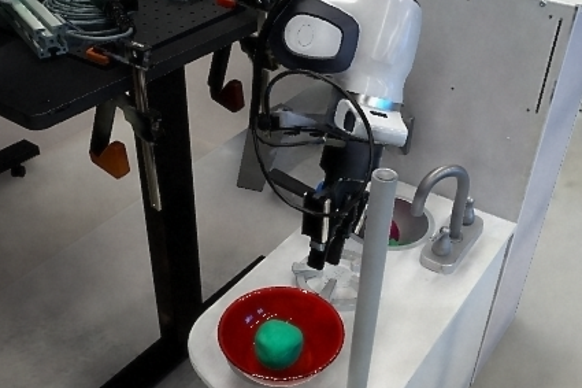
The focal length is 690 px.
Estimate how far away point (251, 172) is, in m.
2.074
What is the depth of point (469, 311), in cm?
113.0
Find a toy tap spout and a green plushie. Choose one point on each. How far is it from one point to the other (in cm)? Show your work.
Toy tap spout: pixel (425, 189), depth ≈ 101.7 cm
Green plushie: pixel (285, 337), depth ≈ 84.3 cm
Difference in the image plane ≈ 27.7 cm
Depth difference = 101.7 - 84.3 = 17.4 cm
Total distance = √(difference in the image plane² + depth difference²) = √(27.7² + 17.4²) = 32.7 cm
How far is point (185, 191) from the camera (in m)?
1.217
